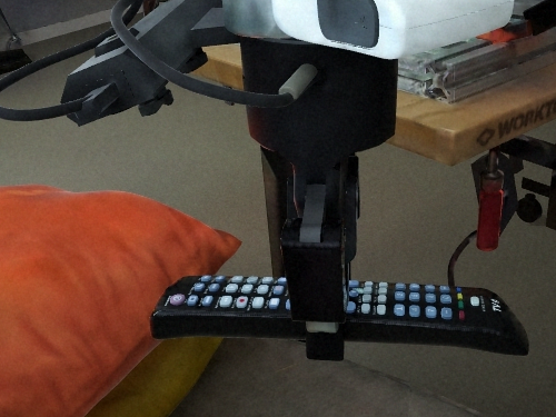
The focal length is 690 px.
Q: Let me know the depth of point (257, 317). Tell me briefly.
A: Maybe 38.2 cm.
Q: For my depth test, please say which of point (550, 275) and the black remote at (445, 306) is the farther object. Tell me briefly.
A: point (550, 275)
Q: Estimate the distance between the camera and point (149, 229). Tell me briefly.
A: Maybe 64.5 cm.
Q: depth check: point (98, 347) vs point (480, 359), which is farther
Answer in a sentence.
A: I think point (480, 359).
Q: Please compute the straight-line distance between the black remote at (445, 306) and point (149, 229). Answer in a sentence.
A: The distance is about 34.3 cm.
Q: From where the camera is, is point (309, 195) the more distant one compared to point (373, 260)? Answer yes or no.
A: no
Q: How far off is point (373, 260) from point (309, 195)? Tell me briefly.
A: Around 152.4 cm.
